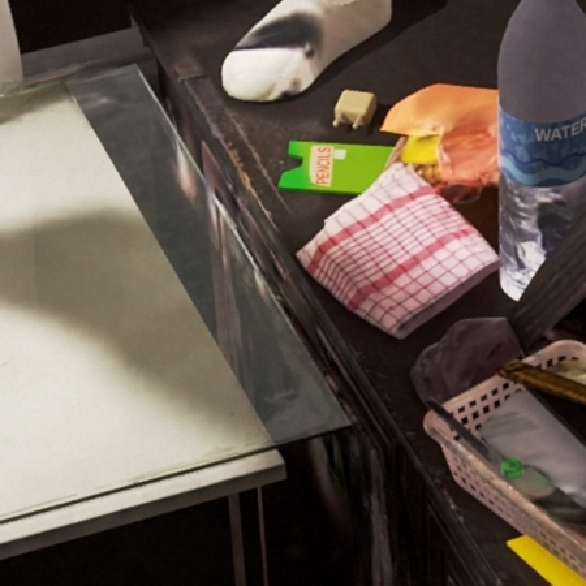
From where the picture was taken, the water bottle located at [560, 128] is about 7.2 ft away.
The spot at pixel [236, 508] lies at roughly 7.6 ft from the camera.
From the lens, the white shoe located at [292, 56] is about 8.4 ft away.
The red checked cloth located at [400, 223] has a depth from the camera of 7.7 ft.
Weighing the cream power plug located at [361, 110] against the spot at pixel [520, 492] for camera distance, the nearer is the spot at pixel [520, 492].
The distance of the white shoe located at [292, 56] from the cream power plug located at [361, 110] is about 0.3 ft.
Measured from the camera, the spot at pixel [80, 541] is 7.5 ft away.
The segment joining the spot at pixel [468, 352] and the red checked cloth located at [400, 223] has a length of 0.6 ft.
